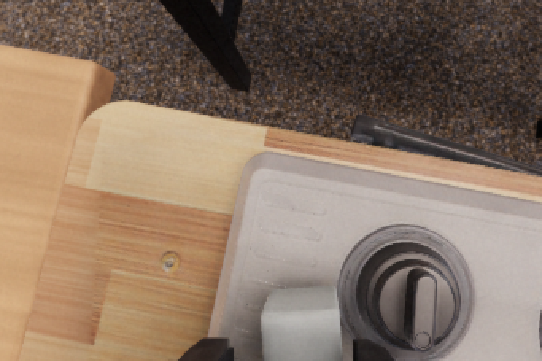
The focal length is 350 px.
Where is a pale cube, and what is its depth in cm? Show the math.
Pixel: (296, 326)
Opposite edges: (262, 343), (341, 338)
Apparent size = √((341 − 262)² + (343 − 338)²) = 79 px
Actual size ≈ 2.3 cm
Depth = focal length × actual size ÷ apparent size = 350 × 2.3 ÷ 79 = 10.2 cm
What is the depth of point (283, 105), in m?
0.69
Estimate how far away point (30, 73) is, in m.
0.18
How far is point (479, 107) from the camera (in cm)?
68.7
